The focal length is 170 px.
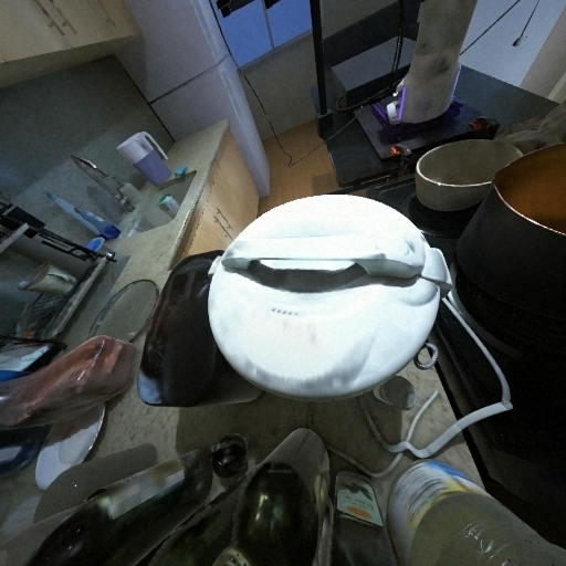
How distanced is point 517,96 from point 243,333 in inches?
42.49

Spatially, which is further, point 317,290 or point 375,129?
point 375,129

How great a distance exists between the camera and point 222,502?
0.201 meters

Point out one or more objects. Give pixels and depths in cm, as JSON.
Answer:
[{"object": "olive oil bottle", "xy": [283, 534], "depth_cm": 12.7}, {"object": "white rice cooker", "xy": [350, 259], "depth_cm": 14.7}]

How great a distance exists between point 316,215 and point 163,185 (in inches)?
60.64

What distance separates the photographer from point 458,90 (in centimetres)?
66.1

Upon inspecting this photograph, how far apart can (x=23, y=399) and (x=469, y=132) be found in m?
1.360

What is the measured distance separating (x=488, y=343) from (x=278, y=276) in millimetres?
338

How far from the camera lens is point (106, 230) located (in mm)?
966

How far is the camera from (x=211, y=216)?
3.771 ft

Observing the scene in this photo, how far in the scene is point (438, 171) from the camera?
406 mm

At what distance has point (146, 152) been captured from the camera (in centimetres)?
112.7

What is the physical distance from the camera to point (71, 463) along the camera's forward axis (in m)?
0.405

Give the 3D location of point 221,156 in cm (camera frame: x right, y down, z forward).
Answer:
(-51.2, -105.6, 143.2)

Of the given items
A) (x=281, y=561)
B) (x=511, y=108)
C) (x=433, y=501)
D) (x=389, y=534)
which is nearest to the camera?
(x=281, y=561)

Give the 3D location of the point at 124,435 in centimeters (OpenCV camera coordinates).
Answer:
(-37.7, 36.2, 40.9)

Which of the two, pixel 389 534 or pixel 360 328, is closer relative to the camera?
pixel 360 328

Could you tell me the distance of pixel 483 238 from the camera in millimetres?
254
